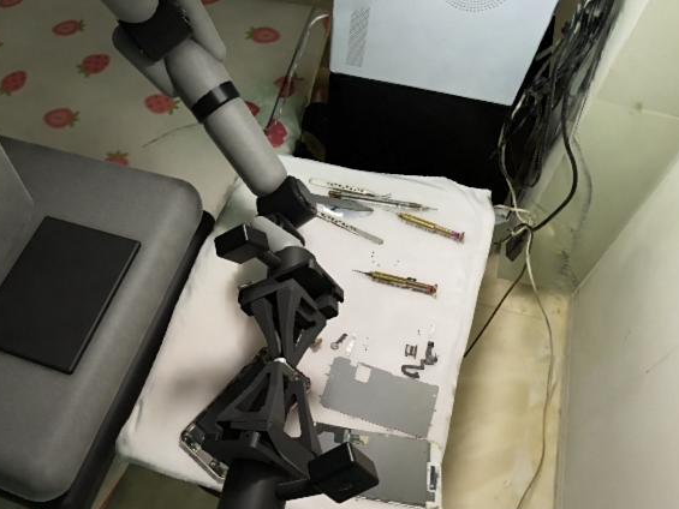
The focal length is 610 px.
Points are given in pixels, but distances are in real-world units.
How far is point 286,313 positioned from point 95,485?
35.3 centimetres

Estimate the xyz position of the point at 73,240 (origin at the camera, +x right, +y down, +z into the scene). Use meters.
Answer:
(-0.358, -0.018, 0.775)

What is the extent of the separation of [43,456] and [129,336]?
0.568ft

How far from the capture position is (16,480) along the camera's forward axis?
24.48 inches

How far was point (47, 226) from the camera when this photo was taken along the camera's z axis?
78.5cm

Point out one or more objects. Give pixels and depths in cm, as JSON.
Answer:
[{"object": "dark grey shield plate", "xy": [415, 411], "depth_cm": 74.7}]

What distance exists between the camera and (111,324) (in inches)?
28.50

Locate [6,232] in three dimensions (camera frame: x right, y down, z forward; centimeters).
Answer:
(-40.2, -2.7, 68.3)

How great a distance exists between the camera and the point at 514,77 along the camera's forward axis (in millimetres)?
866

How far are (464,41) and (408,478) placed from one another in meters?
0.550

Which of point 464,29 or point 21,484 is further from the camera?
point 464,29

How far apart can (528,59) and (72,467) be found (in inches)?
29.59

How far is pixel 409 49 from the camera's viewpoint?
34.28 inches

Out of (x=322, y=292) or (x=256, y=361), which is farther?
(x=256, y=361)

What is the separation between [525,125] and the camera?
37.03 inches

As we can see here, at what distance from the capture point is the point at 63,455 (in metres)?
0.644

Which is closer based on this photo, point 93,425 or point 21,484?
point 21,484

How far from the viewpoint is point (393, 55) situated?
0.884m
